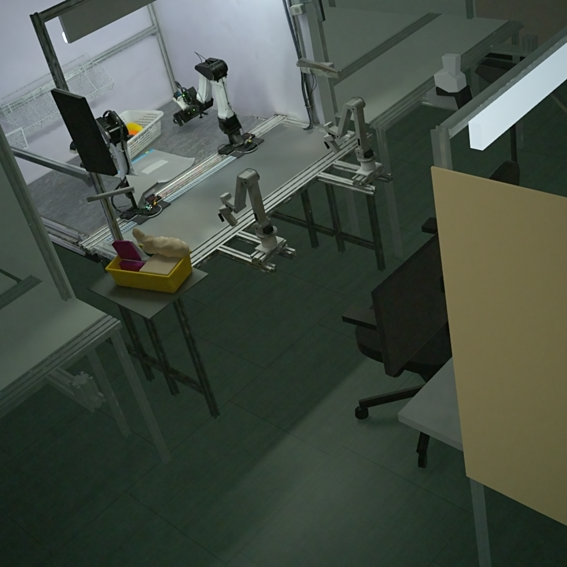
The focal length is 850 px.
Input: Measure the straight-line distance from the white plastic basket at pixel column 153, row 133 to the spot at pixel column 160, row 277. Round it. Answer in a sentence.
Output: The distance is about 1.4 metres.
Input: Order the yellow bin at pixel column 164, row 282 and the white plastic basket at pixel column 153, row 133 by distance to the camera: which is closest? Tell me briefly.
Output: The yellow bin.
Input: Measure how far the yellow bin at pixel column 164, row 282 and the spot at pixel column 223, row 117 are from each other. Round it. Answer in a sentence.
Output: That's roughly 1.1 metres.
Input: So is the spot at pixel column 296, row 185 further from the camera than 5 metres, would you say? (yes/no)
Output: no
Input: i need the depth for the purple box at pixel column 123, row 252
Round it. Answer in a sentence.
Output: The depth is 3.3 metres.
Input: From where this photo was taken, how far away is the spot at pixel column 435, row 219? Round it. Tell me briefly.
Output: Close to 3.3 metres.
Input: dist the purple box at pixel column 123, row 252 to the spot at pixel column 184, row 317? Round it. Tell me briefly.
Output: Close to 0.4 metres.
